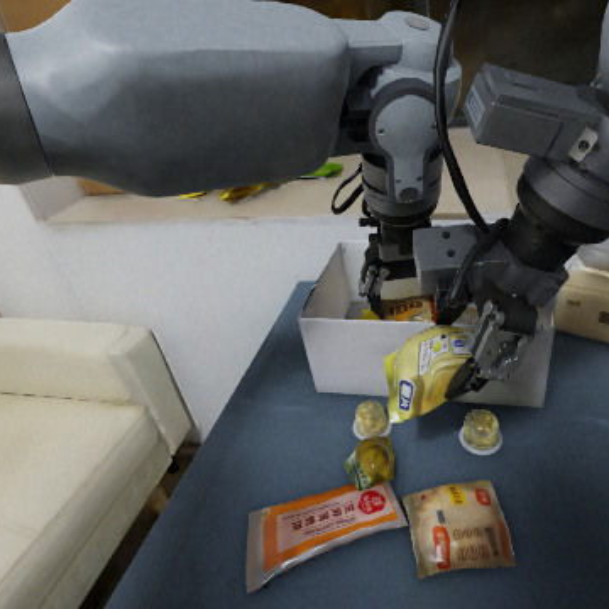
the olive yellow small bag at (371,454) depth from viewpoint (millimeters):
462
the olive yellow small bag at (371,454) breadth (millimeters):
54
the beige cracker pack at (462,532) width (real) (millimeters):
89
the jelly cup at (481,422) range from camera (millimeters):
482
